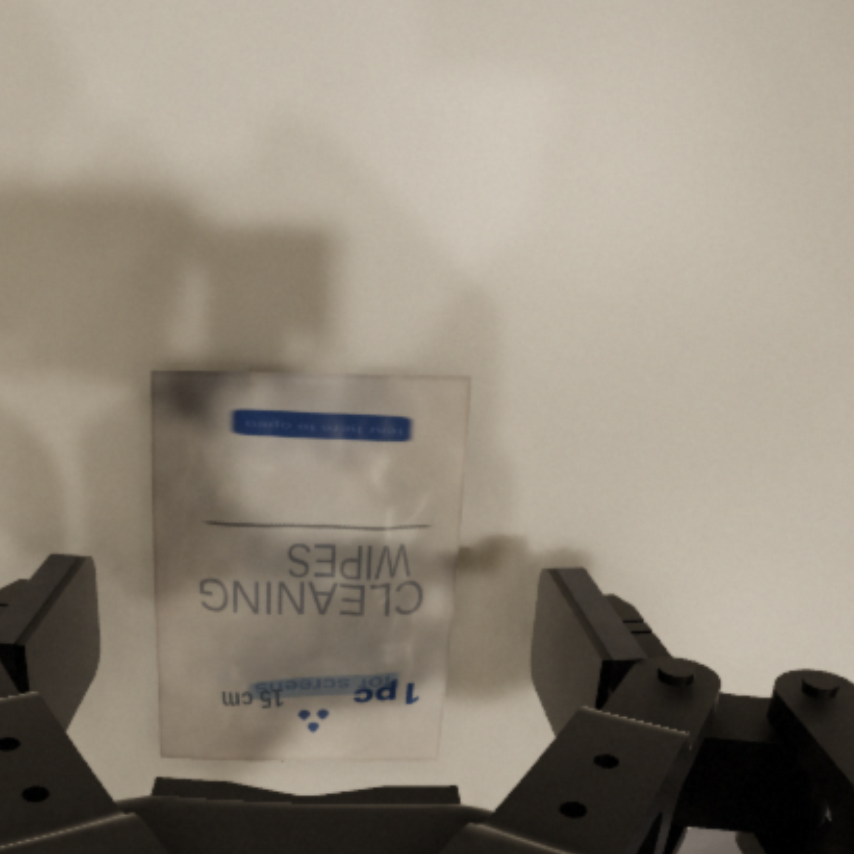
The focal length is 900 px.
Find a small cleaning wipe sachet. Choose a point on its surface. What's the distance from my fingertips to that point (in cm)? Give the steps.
Where the fingertips would meet: at (315, 611), depth ≈ 15.1 cm
Small cleaning wipe sachet: at (296, 521), depth ≈ 16.3 cm
Ahead = object depth - fingertip depth = 16.3 - 15.1 = 1.2 cm
Right of the fingertips ≈ -0.4 cm
Down from the fingertips ≈ -1.4 cm
Total distance = √(ahead² + right² + down²) = √(1.2² + (-0.4)² + (-1.4)²) = 1.9 cm
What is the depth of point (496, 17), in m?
0.149
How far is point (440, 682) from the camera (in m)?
0.170
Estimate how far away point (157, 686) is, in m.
0.172
